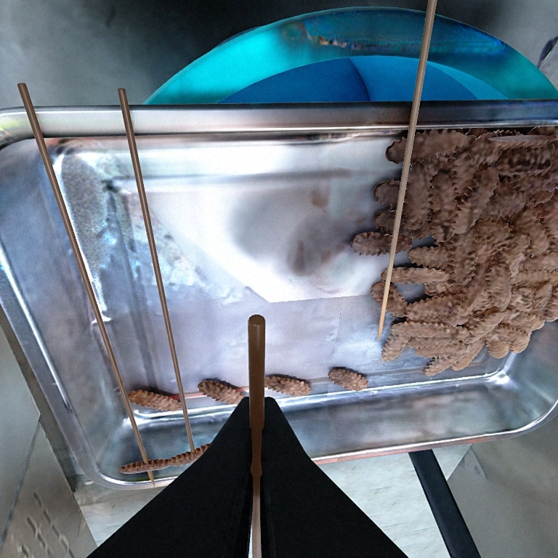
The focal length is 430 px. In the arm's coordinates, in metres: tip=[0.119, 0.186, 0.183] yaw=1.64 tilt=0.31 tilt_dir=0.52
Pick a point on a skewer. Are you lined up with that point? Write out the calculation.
Skewer: at (138, 466)
Going straight down, the gripper lands at: (224, 158)
Error right in the image ≈ -0.077 m
Error up in the image ≈ -0.210 m
Image right, in the arm's axes = (cos(yaw), sin(yaw)) = (cos(1.64), sin(1.64)) = (-0.069, 0.998)
Image up, in the arm's axes = (-sin(yaw), cos(yaw)) = (-0.998, -0.069)
Move = error right × image right + error up × image up = -0.077 × (-0.069, 0.998) + (-0.210) × (-0.998, -0.069) = (0.215, -0.062) m
Goal = tip + move = (0.119, 0.186) + (0.215, -0.062) = (0.334, 0.124) m
Length of the move = √(0.215² + (-0.062)²) = 0.224 m
Lined up (within 0.02 m)? 0.224 ≥ 0.02, so no
